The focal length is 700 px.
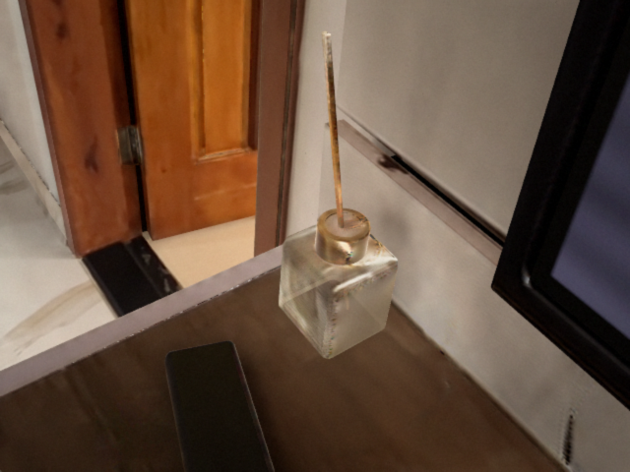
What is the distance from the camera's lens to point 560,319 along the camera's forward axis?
0.239 metres

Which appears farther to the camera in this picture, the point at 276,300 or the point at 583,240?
the point at 276,300

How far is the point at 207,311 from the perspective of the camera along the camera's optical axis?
460mm

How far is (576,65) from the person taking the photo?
192mm

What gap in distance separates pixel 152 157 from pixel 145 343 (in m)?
1.083

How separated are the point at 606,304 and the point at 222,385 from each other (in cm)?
23.5

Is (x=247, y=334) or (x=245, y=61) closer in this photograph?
(x=247, y=334)

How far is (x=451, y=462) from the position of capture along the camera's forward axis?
391 millimetres

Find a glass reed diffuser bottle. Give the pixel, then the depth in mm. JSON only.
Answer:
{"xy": [347, 281], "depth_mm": 400}

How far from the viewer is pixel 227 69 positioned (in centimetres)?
140.6

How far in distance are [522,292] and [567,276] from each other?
21mm

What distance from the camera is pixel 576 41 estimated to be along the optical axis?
18.9 cm

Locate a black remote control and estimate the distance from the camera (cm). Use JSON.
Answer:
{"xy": [212, 435], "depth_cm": 37.3}

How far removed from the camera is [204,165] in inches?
60.79

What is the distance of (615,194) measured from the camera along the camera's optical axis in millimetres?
203

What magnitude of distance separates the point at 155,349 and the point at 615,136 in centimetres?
31.8

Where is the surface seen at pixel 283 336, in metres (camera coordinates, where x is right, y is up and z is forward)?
(-0.020, -0.065, 0.449)

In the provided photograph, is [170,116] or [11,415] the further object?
[170,116]

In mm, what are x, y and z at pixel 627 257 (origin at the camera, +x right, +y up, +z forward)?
(94, -6, 208)
